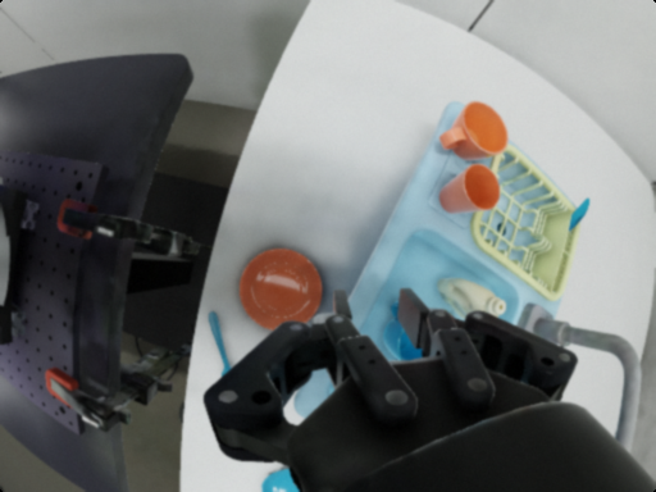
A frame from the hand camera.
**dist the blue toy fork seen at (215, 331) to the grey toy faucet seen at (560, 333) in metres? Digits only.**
0.397

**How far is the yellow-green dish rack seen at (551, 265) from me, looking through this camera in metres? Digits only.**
0.284

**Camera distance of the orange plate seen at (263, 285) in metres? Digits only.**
0.332

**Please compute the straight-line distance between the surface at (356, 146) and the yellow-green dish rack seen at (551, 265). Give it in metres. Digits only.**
0.307

